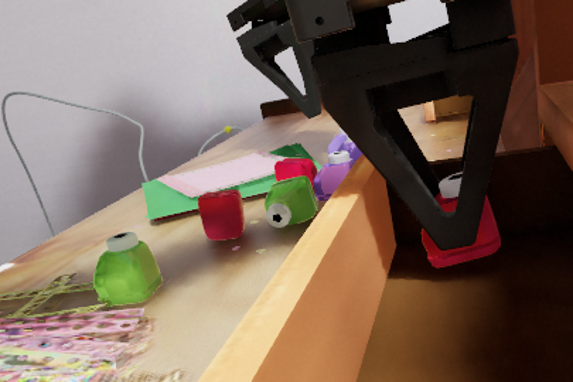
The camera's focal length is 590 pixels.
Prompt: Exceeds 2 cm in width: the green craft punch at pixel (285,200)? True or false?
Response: True

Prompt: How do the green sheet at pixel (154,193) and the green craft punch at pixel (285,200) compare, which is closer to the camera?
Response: The green craft punch

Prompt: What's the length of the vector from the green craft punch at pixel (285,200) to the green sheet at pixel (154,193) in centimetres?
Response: 20.2 cm

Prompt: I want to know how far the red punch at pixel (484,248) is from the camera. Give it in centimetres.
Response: 23.6 cm

